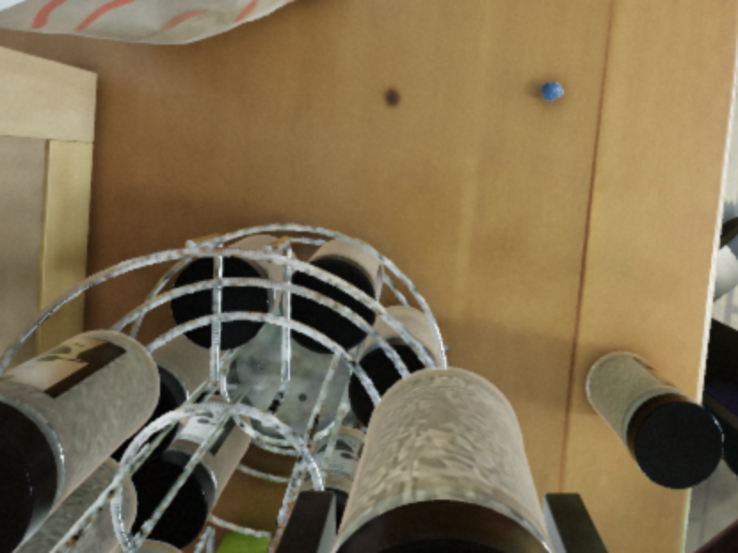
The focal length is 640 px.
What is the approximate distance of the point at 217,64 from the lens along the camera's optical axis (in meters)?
0.383

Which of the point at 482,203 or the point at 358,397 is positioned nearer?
the point at 358,397

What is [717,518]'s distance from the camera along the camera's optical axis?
1346mm

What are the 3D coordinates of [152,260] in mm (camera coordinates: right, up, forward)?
(-74, 7, 229)

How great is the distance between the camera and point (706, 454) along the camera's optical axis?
313 millimetres

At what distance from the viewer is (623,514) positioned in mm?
416

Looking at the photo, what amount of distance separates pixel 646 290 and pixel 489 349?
10.4 centimetres

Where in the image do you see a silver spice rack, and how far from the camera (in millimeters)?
(287, 402), 407 millimeters

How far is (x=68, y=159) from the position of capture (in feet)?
1.218

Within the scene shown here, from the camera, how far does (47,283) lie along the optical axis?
0.370 meters

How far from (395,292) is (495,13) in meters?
0.178

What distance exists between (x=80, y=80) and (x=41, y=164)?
0.055 m

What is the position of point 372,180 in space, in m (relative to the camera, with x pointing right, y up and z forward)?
(0.003, 0.060, 0.389)

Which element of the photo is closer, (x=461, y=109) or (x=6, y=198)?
(x=6, y=198)

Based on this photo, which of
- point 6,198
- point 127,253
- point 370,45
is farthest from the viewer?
point 127,253

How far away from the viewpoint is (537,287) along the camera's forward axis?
39.4 cm

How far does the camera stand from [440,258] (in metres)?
0.395

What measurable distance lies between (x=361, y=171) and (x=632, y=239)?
17.2cm
